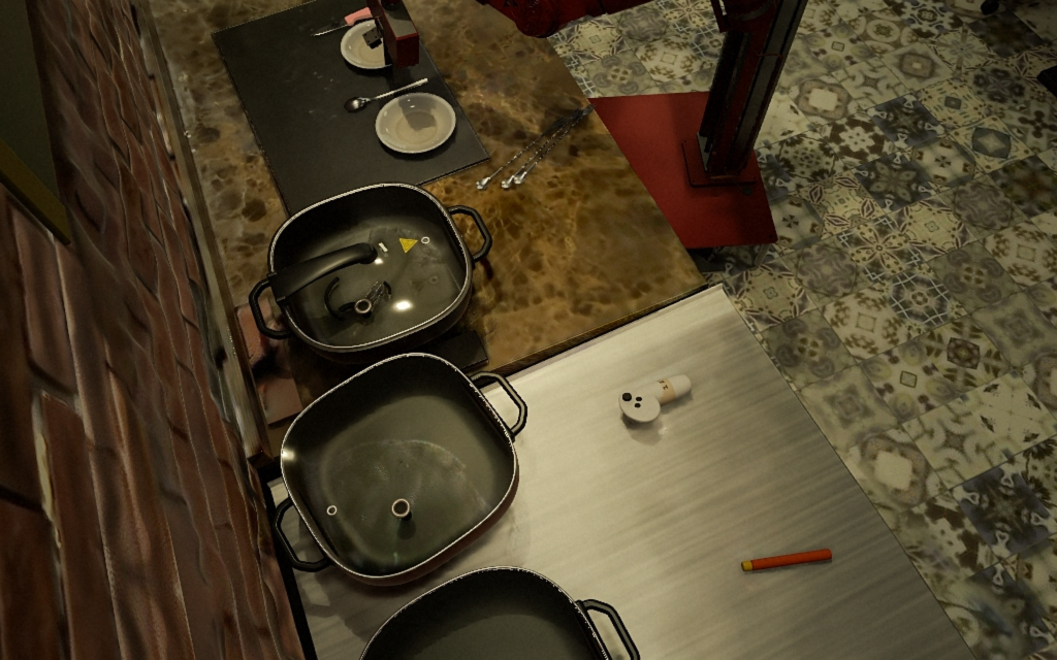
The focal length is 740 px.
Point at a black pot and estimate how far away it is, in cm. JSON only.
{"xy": [402, 343], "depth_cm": 114.6}
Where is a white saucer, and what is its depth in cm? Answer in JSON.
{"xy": [413, 114], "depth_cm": 150.7}
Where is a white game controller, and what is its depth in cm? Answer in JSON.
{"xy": [666, 389], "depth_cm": 120.5}
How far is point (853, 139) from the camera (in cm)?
251.6
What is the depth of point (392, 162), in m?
1.456
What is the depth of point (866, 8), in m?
2.819
